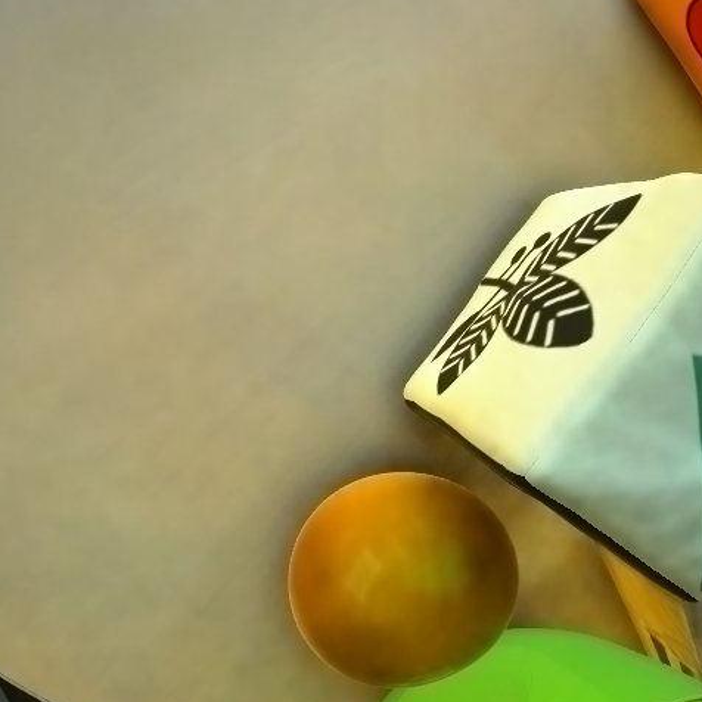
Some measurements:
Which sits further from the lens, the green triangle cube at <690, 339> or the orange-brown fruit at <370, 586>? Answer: The orange-brown fruit
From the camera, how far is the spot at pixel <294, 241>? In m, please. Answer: 0.153 metres
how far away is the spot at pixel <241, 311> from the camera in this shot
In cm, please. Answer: 15.2 centimetres
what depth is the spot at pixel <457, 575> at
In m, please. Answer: 0.128 metres
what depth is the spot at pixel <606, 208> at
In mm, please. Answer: 124 millimetres
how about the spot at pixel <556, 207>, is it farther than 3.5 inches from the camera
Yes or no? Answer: Yes
